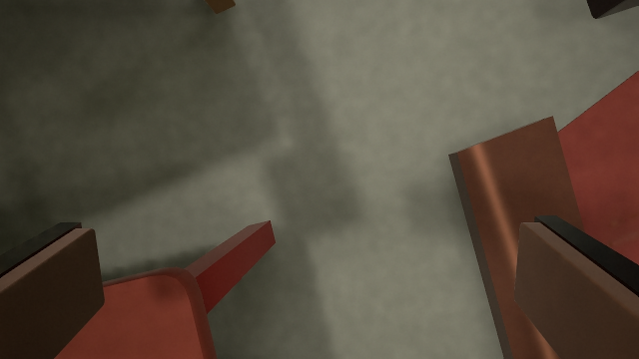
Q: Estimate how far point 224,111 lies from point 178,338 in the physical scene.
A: approximately 50.3cm
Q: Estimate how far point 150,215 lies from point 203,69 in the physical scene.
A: approximately 27.4cm
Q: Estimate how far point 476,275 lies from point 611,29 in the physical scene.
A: approximately 46.5cm
